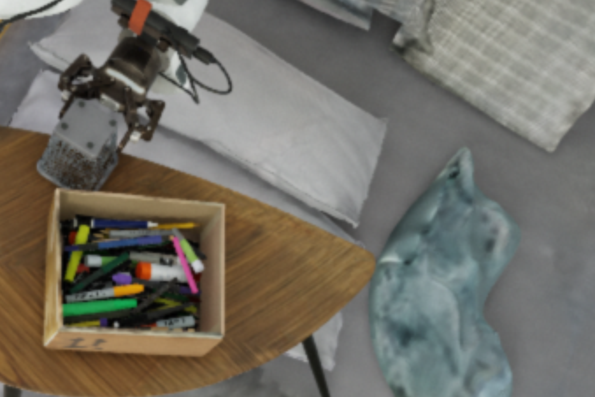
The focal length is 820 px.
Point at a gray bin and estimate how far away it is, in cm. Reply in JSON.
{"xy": [83, 120], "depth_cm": 113.8}
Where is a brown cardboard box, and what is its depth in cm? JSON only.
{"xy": [211, 220], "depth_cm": 120.2}
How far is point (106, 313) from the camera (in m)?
1.119
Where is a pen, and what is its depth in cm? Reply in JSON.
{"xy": [153, 241], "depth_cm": 115.6}
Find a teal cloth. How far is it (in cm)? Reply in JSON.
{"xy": [427, 294], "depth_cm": 183.1}
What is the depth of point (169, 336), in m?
1.096
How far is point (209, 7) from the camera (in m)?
2.018
